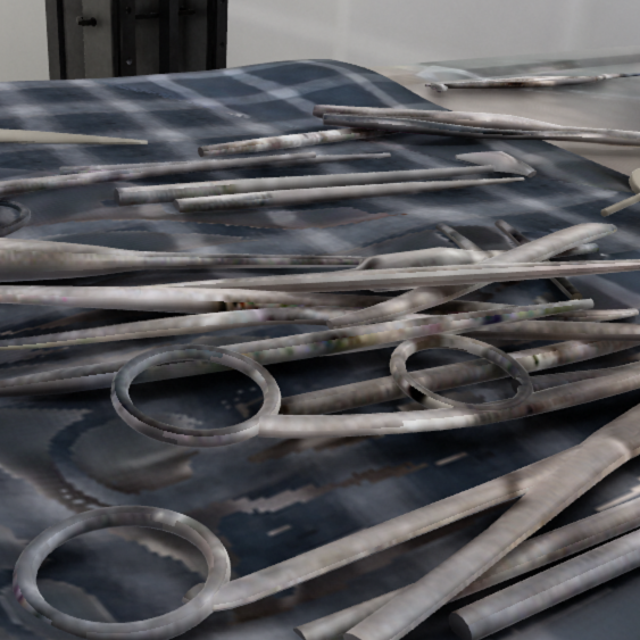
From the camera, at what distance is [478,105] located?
1.463 ft

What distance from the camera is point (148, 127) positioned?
35.5 centimetres

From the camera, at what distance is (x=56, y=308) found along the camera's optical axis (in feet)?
0.68

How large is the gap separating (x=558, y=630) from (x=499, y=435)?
1.91 inches

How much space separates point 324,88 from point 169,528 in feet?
1.07

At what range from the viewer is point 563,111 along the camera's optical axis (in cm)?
44.4

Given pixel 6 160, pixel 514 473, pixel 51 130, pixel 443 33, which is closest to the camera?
pixel 514 473

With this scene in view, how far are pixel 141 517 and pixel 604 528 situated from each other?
2.82 inches

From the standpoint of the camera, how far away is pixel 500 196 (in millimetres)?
306

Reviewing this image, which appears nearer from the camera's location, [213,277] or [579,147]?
[213,277]

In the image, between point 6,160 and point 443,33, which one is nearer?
point 6,160

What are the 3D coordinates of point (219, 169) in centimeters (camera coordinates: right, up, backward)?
(-3.4, 5.1, -30.7)

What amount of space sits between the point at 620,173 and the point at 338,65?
6.76 inches

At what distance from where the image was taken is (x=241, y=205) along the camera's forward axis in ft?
0.89

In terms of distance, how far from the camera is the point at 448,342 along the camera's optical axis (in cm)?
18.7

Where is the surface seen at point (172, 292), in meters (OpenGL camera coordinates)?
(-0.032, 0.006, -0.198)

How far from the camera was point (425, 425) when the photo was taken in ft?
0.53
